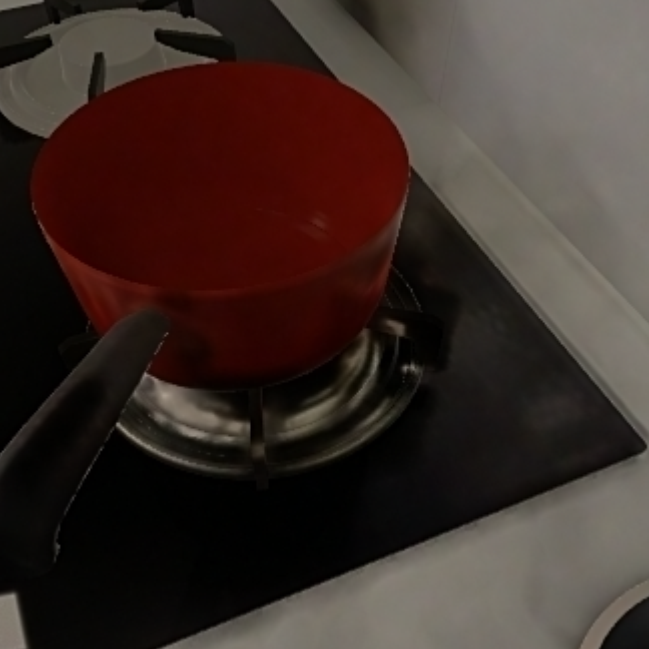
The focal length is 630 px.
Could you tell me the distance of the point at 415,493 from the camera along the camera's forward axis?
0.362 metres

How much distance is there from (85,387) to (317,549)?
16.2 cm

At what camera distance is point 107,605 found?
308 millimetres

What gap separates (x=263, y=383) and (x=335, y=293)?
6.4cm

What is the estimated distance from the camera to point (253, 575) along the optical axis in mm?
322

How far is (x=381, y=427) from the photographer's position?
38.7 cm

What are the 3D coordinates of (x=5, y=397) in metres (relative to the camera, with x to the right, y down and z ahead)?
(-0.211, 0.049, 0.406)

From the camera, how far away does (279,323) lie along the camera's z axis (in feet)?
0.992

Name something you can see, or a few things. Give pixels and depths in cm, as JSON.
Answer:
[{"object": "stove burner", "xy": [421, 327], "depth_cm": 40.4}, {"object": "red pot", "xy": [181, 239], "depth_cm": 44.3}]

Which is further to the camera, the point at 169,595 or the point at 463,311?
the point at 463,311

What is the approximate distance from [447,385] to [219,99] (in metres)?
0.223

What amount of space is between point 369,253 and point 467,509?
157mm

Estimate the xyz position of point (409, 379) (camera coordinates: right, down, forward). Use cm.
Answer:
(5.3, 3.9, 41.3)

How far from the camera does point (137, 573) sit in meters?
0.321

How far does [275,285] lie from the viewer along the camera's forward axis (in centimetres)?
28.4

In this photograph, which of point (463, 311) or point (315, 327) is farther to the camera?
point (463, 311)

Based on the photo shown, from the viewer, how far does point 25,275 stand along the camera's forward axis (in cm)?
48.8
